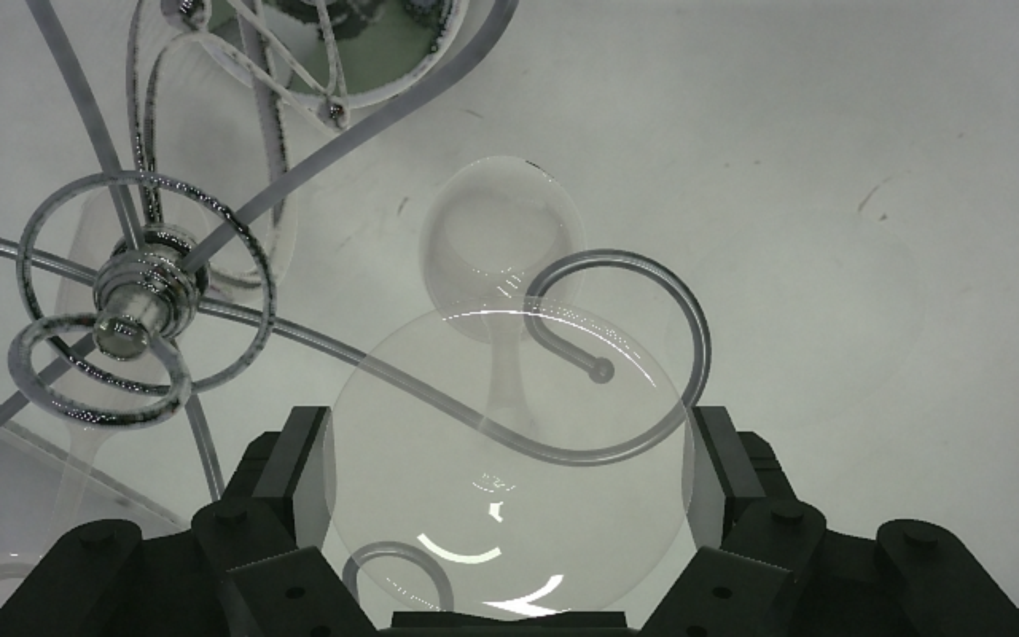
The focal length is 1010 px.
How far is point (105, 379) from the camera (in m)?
0.239
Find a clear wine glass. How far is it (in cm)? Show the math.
Pixel: (580, 494)
Opposite edges: (380, 341), (692, 490)
Size in pixels = √((692 - 380)² + (490 - 341)²) = 346 px
Physical size ≈ 6.4 cm
Depth = focal length × physical size / size in pixels = 1010 × 6.4 / 346 = 18.7 cm
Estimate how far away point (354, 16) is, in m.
0.495
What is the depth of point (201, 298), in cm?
23.1
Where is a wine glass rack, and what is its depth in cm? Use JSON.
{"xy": [314, 42], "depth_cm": 50.1}
